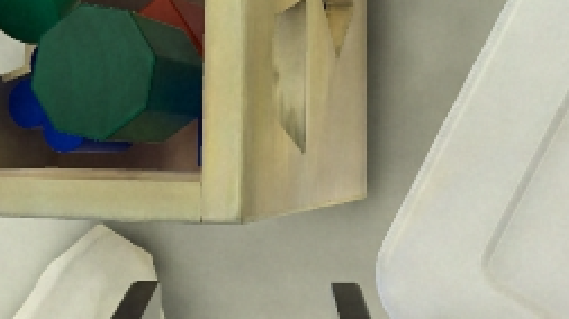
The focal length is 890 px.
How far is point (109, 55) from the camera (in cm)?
25.3
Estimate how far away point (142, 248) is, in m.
0.366
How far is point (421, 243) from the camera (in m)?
0.213
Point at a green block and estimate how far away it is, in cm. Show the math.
Location: (145, 84)
Opposite edges: (110, 141), (128, 11)
Span in pixels = √((128 − 110)² + (141 − 11)²) = 131 px
Actual span ≈ 3.7 cm
Distance = focal length × actual span / span in pixels = 890 × 3.7 / 131 = 25.1 cm
